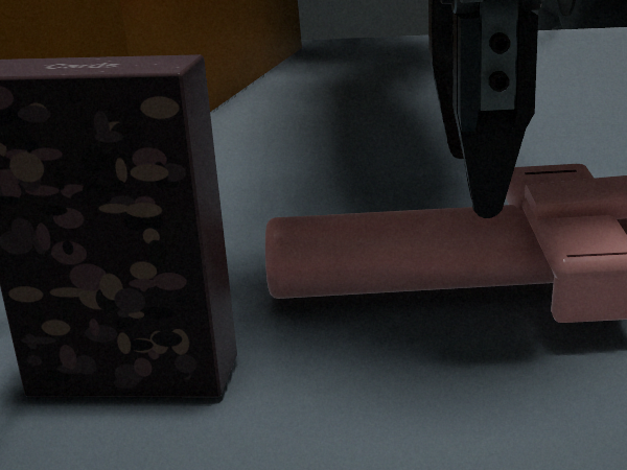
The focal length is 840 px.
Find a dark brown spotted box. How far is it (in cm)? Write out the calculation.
Location: (139, 188)
Opposite edges: (77, 57), (115, 396)
Size in pixels = √((115 - 77)² + (396 - 57)²) = 341 px
True size ≈ 9.1 cm
Depth = focal length × true size / size in pixels = 840 × 9.1 / 341 = 22.4 cm
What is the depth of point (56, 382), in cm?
22.9
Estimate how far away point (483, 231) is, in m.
0.270
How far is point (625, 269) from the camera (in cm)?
23.6
